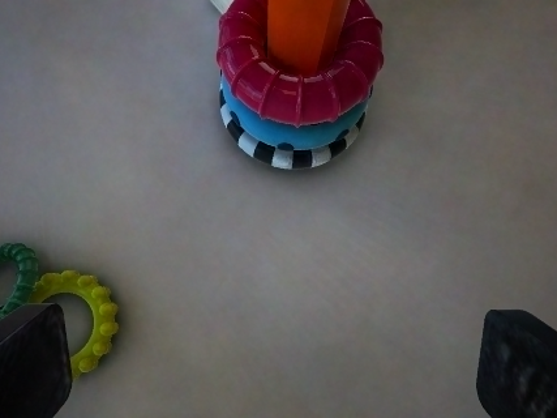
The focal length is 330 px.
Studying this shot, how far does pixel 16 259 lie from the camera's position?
20.1 cm

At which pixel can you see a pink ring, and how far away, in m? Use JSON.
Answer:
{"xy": [274, 96], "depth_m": 0.171}

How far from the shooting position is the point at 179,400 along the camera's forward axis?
0.206 meters

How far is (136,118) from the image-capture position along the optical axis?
0.245m

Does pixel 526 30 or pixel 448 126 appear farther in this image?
pixel 526 30

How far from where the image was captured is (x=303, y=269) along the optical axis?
228 millimetres

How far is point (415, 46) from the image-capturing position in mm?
272

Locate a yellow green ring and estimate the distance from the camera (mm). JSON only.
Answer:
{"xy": [98, 299], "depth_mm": 206}

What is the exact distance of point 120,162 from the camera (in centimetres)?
23.7

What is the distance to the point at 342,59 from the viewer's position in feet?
0.584

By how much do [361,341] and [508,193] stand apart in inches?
6.05

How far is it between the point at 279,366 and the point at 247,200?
0.368 ft

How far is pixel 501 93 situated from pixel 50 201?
349 millimetres

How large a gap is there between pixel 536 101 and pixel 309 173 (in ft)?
0.631

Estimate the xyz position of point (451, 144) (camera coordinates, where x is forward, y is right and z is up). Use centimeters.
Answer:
(25.5, 13.2, 4.9)

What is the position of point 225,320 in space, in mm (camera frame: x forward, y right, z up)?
(218, -35, -74)

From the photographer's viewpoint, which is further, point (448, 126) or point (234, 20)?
point (448, 126)

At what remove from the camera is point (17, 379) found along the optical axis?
5.5cm

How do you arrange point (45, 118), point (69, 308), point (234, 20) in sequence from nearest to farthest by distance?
1. point (234, 20)
2. point (69, 308)
3. point (45, 118)
